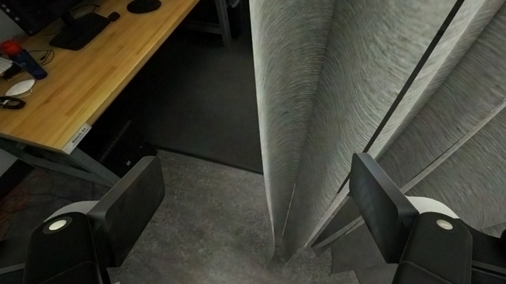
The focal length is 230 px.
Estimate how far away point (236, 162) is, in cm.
179.3
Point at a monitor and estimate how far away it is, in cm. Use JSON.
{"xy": [33, 1], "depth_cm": 130.5}
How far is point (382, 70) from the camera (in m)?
0.155
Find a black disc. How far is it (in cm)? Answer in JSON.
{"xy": [155, 6], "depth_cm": 172.7}
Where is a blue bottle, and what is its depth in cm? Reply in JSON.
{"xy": [17, 57], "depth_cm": 117.8}
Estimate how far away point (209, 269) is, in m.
1.395
